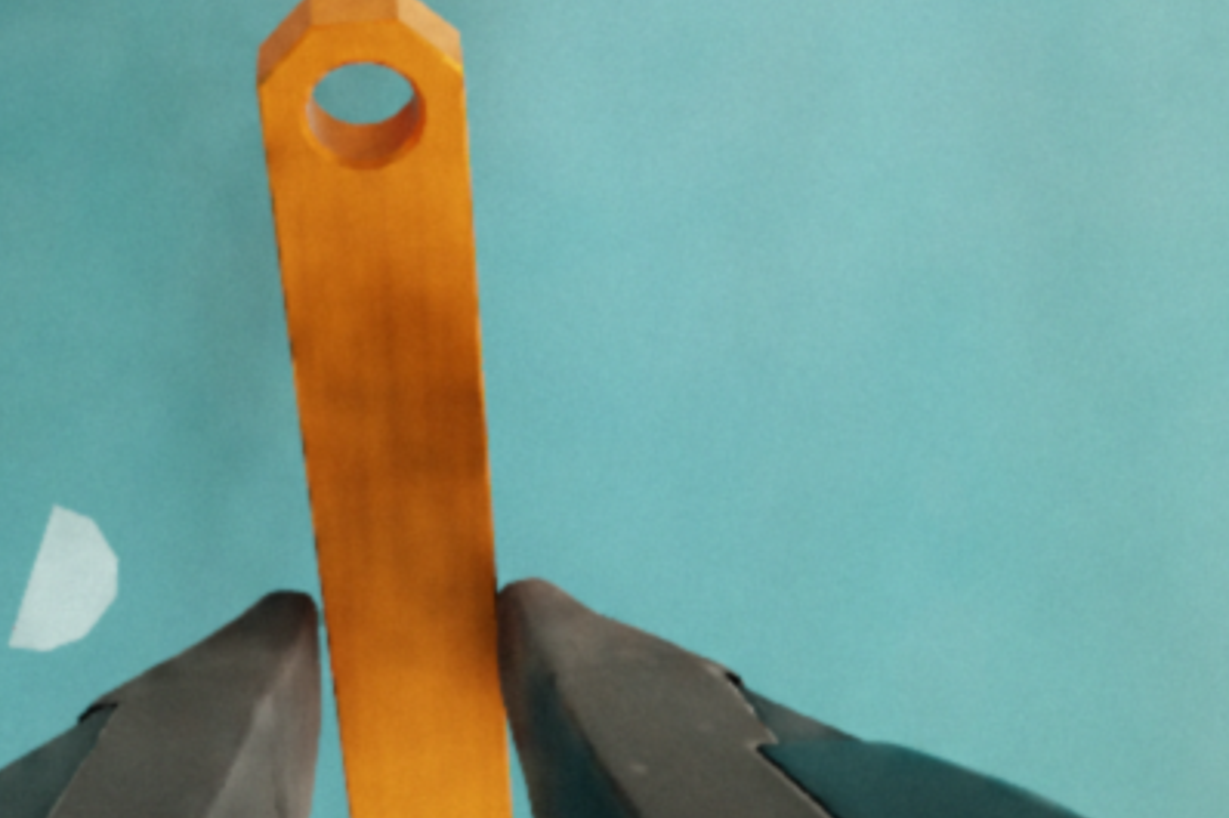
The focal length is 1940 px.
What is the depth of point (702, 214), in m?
0.28
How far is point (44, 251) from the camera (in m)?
0.24
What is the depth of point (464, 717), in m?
0.16
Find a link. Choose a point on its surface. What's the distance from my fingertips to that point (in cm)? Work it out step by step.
Where the fingertips would meet: pixel (409, 586), depth ≈ 15.7 cm
Link: pixel (409, 652), depth ≈ 15.8 cm
Ahead = object depth − fingertip depth = 15.8 − 15.7 = 0.1 cm
Right of the fingertips ≈ 0.0 cm
Down from the fingertips ≈ 0.6 cm
Straight-line distance = √(ahead² + right² + down²) = √(0.1² + 0.0² + 0.6²) = 0.6 cm
